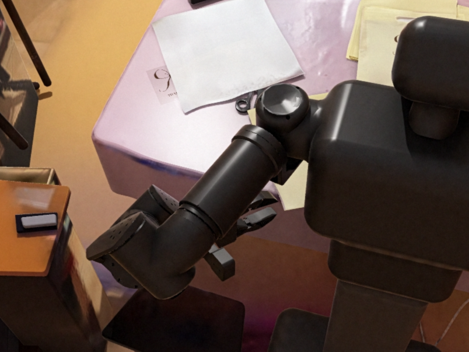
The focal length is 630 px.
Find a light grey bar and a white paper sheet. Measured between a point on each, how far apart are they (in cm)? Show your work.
Light grey bar: at (33, 220), depth ≈ 144.1 cm
White paper sheet: at (200, 49), depth ≈ 169.0 cm
Difference in the image plane ≈ 57.1 cm
Depth difference = 169.0 - 144.1 = 24.9 cm
Distance = sqrt(difference in the image plane^2 + depth difference^2) = sqrt(57.1^2 + 24.9^2) = 62.3 cm
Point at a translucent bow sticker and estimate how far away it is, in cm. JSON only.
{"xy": [166, 82], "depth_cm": 162.3}
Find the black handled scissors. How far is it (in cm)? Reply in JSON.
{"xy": [245, 111], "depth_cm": 155.0}
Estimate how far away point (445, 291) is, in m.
1.106
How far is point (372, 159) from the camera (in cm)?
89.8
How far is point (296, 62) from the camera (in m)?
1.643
